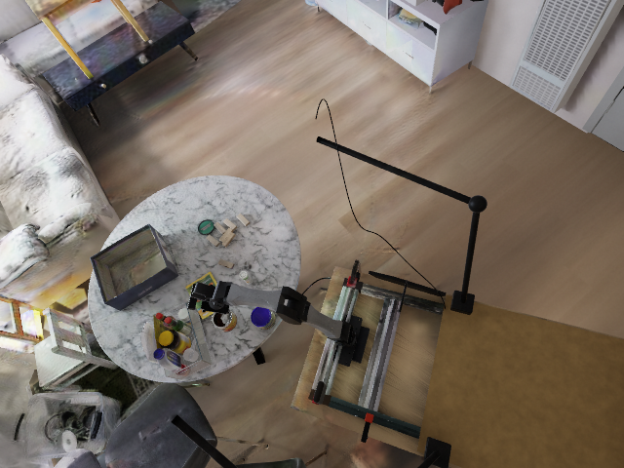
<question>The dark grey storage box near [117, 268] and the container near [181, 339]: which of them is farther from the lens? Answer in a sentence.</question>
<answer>Of the dark grey storage box near [117, 268] and the container near [181, 339], the one with the larger depth is the dark grey storage box.</answer>
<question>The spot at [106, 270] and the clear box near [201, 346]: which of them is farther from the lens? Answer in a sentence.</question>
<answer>Of the spot at [106, 270] and the clear box near [201, 346], the one with the larger depth is the spot at [106, 270].</answer>
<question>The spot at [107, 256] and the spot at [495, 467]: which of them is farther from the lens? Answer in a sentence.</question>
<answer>Of the spot at [107, 256] and the spot at [495, 467], the one with the larger depth is the spot at [107, 256].</answer>
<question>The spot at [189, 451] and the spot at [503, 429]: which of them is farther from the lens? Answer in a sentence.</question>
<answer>Of the spot at [189, 451] and the spot at [503, 429], the one with the larger depth is the spot at [189, 451].</answer>
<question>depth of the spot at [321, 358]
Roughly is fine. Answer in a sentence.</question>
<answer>Seen from the camera, the spot at [321, 358] lies at a depth of 1.5 meters.</answer>
